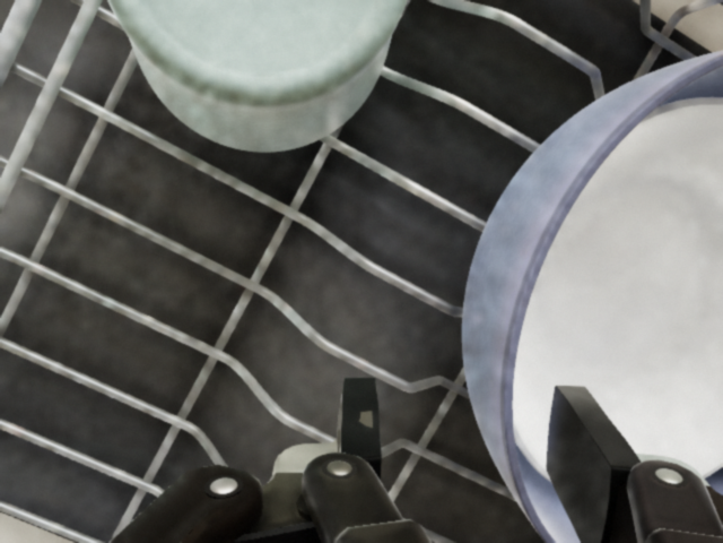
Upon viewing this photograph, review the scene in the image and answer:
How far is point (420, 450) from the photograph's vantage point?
0.970ft

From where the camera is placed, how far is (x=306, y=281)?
30.6 centimetres

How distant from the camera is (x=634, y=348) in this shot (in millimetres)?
278

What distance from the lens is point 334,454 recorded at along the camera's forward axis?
0.12 m

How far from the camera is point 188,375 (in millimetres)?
310

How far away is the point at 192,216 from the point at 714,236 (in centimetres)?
20.0

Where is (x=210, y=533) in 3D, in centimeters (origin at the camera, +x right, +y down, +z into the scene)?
(-2.1, 3.7, 10.5)

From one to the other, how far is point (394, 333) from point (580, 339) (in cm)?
8.0

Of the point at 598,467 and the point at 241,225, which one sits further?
the point at 241,225

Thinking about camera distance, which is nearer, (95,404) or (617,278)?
(617,278)

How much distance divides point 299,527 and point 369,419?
3.5 centimetres

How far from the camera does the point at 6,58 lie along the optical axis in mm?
184

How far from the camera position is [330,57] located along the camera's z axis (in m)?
0.14

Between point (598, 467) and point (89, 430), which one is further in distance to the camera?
point (89, 430)

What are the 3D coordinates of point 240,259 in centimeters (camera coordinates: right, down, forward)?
(-5.0, -0.5, 30.2)

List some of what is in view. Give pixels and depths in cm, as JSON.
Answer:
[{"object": "blue bowl", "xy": [511, 263], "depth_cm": 19.0}]

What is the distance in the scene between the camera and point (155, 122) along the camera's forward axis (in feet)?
0.94

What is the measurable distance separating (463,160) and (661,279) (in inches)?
3.52
